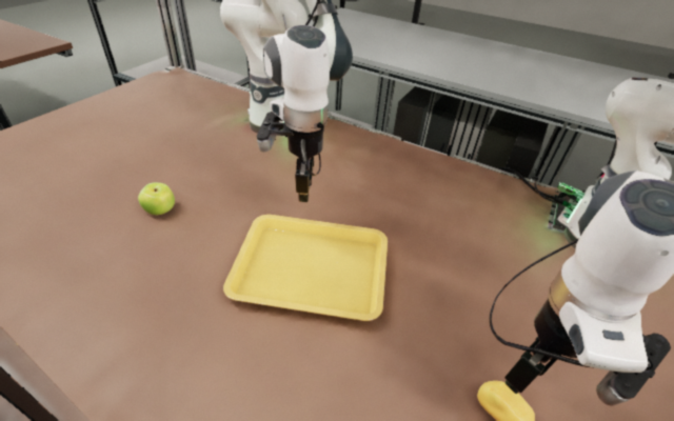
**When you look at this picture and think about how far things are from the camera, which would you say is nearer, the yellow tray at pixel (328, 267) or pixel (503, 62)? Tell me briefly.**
the yellow tray at pixel (328, 267)

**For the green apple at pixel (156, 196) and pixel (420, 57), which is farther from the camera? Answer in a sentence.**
It's pixel (420, 57).

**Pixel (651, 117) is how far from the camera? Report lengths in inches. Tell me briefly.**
Somewhere near 30.6in.

